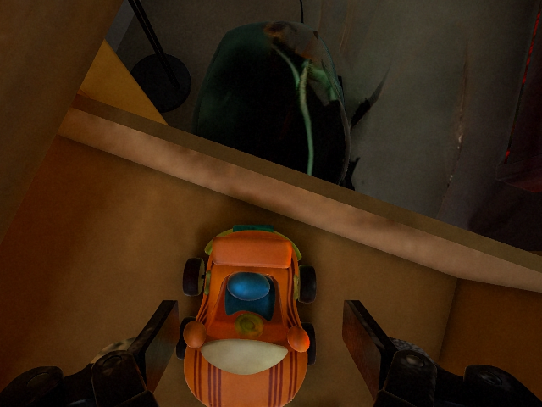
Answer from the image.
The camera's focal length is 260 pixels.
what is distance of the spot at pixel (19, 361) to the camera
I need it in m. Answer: 0.191 m
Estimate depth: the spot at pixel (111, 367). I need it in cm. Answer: 7.7 cm
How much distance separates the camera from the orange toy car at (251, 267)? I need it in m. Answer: 0.163 m
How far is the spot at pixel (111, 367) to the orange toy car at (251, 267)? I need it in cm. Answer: 9.4 cm
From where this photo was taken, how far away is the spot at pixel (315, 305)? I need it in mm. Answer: 213 mm
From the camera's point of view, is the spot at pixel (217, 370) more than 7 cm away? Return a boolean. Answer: True
